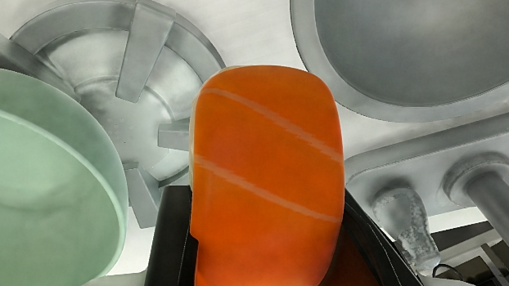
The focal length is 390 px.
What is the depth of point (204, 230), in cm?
6.2
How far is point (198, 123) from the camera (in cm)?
6.3
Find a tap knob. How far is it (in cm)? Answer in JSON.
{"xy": [391, 205], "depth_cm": 22.4}
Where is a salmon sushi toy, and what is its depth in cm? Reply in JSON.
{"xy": [237, 171], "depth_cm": 6.1}
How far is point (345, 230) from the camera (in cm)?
6.6
